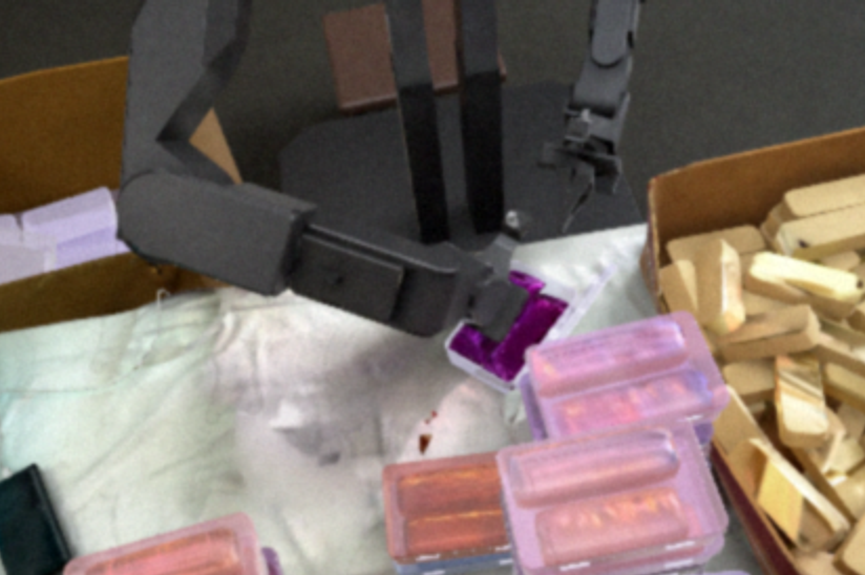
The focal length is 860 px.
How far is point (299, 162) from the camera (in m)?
1.602
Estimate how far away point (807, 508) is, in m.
0.814
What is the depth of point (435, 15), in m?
1.802
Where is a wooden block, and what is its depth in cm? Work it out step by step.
Pixel: (847, 229)
Edge pixels: (825, 214), (835, 255)
Size in the image = √((835 - 825)² + (255 - 214)²) = 42 px
Physical size ≈ 4.8 cm
Depth = focal length · physical size / size in the image = 860 · 4.8 / 42 = 98.3 cm
